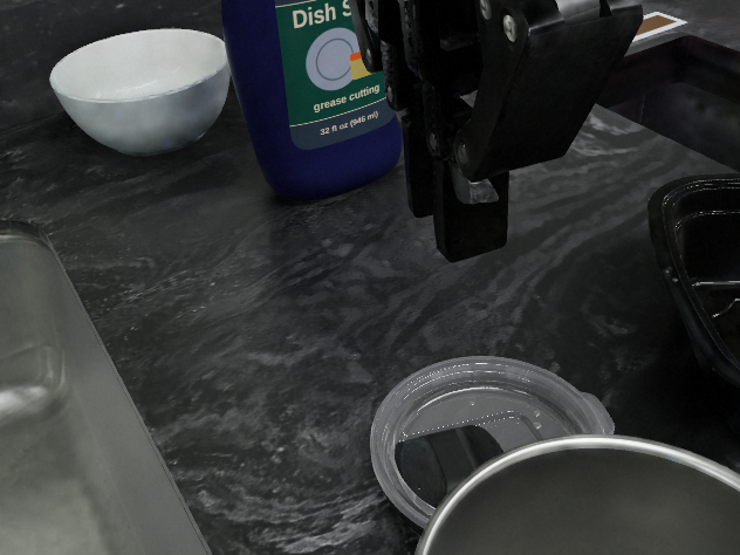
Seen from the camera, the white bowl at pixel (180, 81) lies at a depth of 58 cm.
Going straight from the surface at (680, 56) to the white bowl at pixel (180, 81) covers 40 cm.
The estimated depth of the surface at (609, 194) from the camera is 46 cm.
